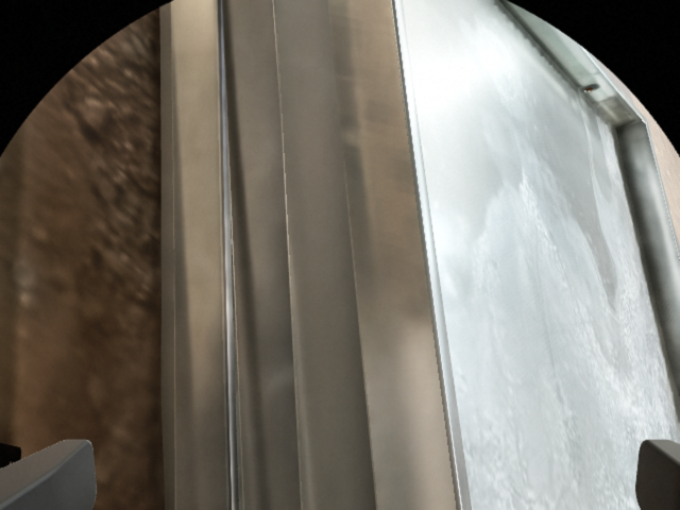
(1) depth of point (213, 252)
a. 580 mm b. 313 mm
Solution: b
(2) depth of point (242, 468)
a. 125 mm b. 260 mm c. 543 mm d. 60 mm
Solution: b
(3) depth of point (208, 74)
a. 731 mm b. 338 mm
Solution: b
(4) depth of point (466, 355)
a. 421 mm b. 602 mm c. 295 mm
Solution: c
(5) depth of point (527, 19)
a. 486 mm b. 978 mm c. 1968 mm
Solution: a
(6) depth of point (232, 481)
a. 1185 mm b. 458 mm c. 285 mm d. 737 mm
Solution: c
